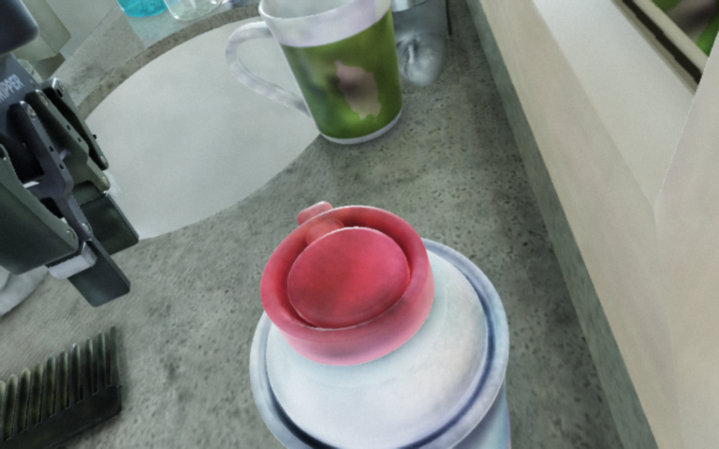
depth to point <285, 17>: 33.3 cm
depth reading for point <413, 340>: 8.9 cm
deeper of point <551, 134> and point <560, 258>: Point <560, 258>
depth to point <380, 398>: 8.7 cm
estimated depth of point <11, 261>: 19.0 cm
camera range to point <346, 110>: 32.8 cm
